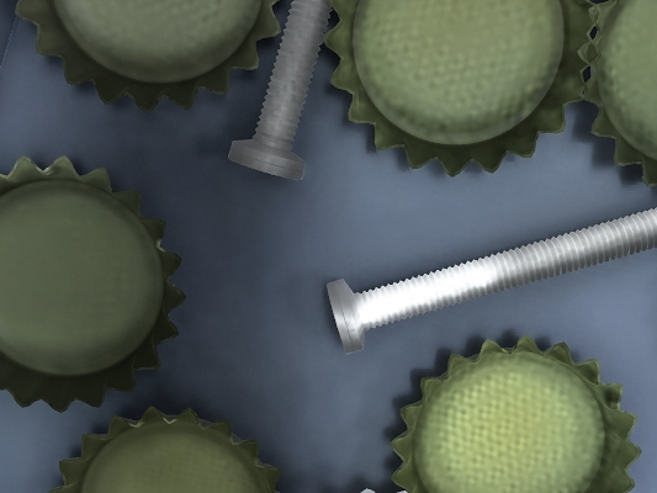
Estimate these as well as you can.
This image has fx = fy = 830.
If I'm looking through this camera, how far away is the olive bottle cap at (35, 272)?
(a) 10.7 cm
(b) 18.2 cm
(a) 10.7 cm
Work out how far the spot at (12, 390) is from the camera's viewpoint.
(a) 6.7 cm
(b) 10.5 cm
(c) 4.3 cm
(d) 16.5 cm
(b) 10.5 cm
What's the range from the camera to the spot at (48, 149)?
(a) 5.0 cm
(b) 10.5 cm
(b) 10.5 cm
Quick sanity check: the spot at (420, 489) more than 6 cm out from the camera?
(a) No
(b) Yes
(b) Yes
